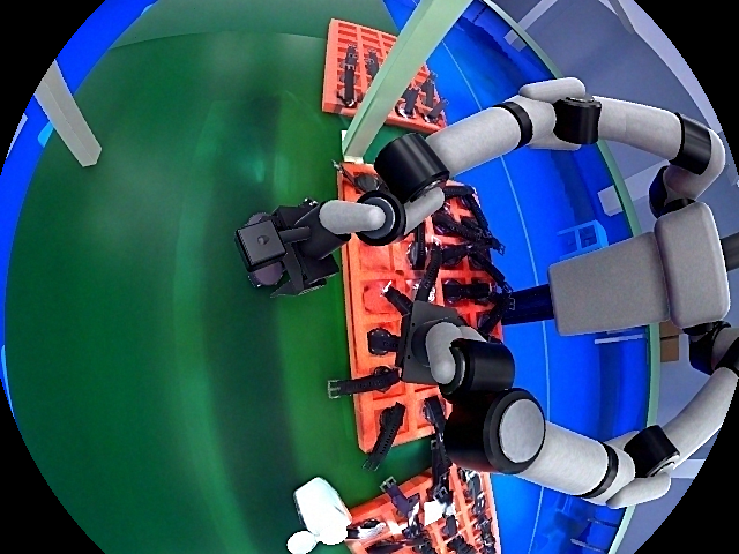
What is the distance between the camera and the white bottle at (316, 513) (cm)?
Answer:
The depth is 24.9 centimeters.
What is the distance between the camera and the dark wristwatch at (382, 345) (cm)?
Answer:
The depth is 39.2 centimeters.
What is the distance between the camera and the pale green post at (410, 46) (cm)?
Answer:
The depth is 24.6 centimeters.
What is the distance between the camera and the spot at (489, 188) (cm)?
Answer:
The depth is 179.6 centimeters.
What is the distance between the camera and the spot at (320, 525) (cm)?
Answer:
The depth is 22.9 centimeters.
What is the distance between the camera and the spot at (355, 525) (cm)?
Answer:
The depth is 30.5 centimeters.
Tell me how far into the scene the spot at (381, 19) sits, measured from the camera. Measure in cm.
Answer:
It's roughly 73.1 centimeters from the lens.
